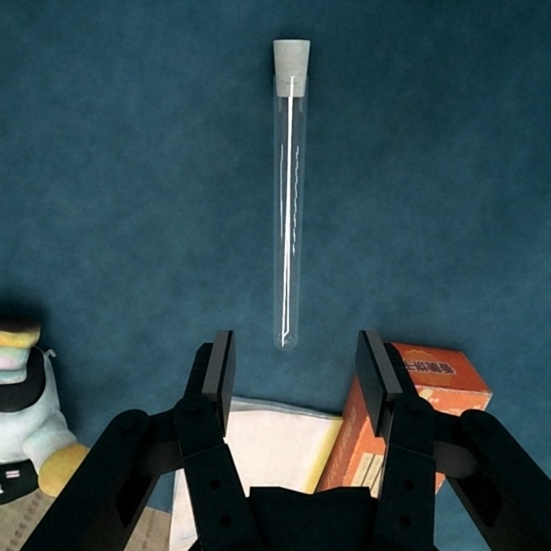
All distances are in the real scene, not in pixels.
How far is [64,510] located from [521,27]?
0.975 feet

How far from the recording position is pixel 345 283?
0.958 ft

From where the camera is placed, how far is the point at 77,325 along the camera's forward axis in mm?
309

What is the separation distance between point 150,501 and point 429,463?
1.399ft

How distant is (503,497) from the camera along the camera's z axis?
0.322 ft

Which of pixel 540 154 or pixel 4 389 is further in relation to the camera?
pixel 4 389

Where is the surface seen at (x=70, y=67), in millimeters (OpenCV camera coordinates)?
(-119, -121, 220)

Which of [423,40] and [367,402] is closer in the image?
[367,402]

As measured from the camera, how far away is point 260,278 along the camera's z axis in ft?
0.949

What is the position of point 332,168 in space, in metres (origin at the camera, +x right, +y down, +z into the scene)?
(0.037, -0.070, 0.249)

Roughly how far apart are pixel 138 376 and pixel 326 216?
8.56 inches

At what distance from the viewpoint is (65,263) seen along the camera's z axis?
28.1 cm

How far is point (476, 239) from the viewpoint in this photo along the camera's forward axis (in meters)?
0.275

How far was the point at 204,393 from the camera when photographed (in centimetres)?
12.5

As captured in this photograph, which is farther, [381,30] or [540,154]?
[540,154]

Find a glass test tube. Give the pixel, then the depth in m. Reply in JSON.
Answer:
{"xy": [290, 259], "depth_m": 0.259}

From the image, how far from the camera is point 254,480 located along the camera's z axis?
39.2cm

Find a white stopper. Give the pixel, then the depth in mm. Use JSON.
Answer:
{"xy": [291, 54], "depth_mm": 200}

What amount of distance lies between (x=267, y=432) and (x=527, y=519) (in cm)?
28.8
